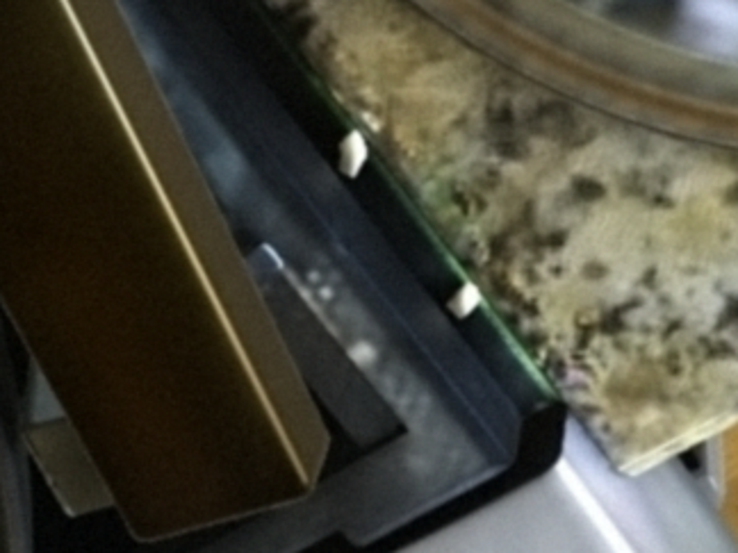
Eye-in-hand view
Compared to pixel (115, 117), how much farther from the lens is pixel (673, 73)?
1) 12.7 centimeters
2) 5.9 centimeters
1
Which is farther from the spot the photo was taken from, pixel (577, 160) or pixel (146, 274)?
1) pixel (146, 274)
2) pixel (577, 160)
2
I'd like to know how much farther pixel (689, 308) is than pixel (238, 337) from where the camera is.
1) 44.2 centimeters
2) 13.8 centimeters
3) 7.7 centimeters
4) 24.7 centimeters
2
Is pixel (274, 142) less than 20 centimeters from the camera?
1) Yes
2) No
2
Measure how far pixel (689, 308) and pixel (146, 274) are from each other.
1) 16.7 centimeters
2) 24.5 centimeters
1
